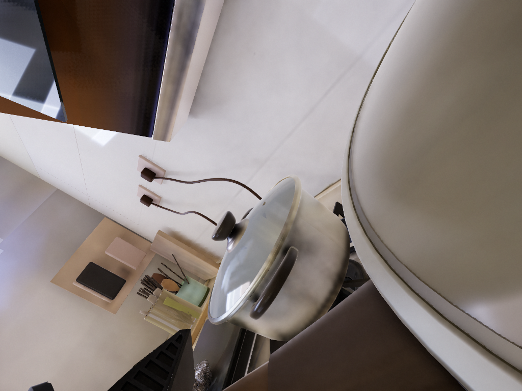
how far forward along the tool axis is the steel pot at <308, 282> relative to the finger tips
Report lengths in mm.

~153 millimetres

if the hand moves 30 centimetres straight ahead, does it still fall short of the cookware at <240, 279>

no

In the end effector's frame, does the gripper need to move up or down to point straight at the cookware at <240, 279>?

down

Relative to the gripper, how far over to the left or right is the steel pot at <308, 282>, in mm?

44 millimetres right

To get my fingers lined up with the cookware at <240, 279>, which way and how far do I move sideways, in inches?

1.0 inches left

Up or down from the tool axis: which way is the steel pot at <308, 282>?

down

